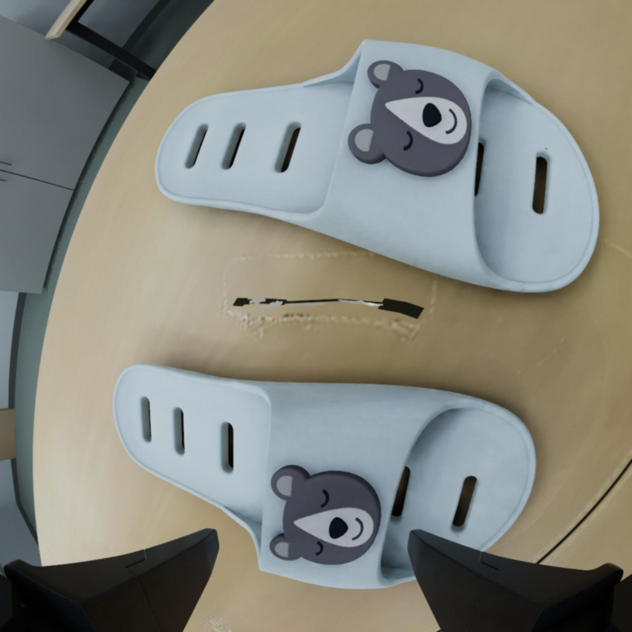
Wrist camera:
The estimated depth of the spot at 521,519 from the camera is 0.116m.
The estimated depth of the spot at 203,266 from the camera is 0.193m.
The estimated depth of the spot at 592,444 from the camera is 0.105m.
